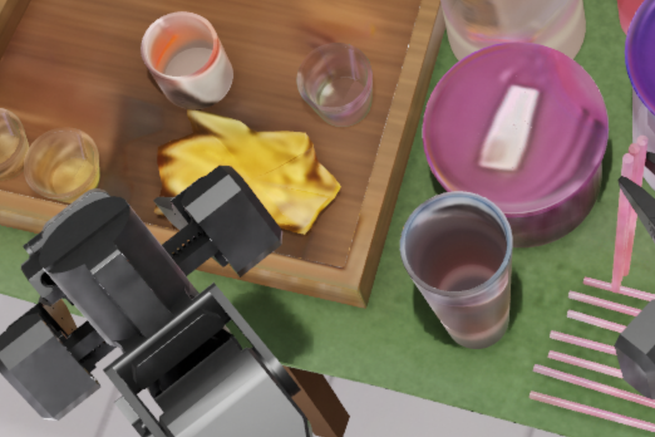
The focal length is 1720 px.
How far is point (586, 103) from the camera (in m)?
1.34
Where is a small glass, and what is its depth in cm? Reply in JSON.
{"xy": [326, 88], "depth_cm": 146.4}
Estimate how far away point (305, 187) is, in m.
1.42
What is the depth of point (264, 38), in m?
1.49
